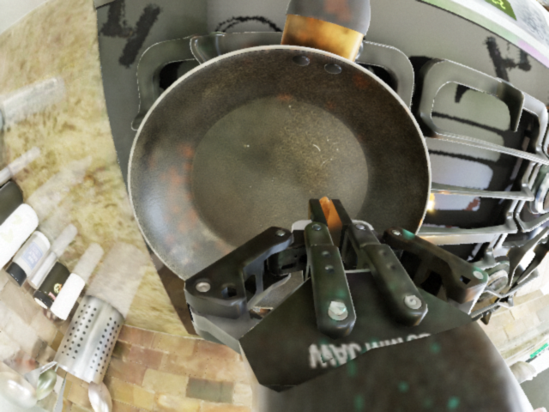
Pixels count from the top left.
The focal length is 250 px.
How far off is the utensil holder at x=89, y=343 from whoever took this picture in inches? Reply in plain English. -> The utensil holder at x=89, y=343 lies at roughly 13.4 in from the camera.
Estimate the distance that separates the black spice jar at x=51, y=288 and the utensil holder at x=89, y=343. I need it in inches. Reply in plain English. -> The segment joining the black spice jar at x=51, y=288 and the utensil holder at x=89, y=343 has a length of 5.1 in.
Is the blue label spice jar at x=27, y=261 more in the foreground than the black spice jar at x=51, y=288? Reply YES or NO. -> YES
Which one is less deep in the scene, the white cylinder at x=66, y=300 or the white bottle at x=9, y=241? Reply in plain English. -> From the camera's viewpoint, the closer of the white cylinder at x=66, y=300 and the white bottle at x=9, y=241 is the white bottle.
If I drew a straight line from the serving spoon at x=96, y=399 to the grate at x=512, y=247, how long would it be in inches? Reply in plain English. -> The grate at x=512, y=247 lies at a distance from the serving spoon at x=96, y=399 of about 30.9 in.
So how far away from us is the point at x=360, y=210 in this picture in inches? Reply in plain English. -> The point at x=360, y=210 has a depth from the camera of 7.6 in.
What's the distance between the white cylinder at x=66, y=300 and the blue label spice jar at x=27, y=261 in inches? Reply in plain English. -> A string stretched from the white cylinder at x=66, y=300 to the blue label spice jar at x=27, y=261 would measure 4.3 in.
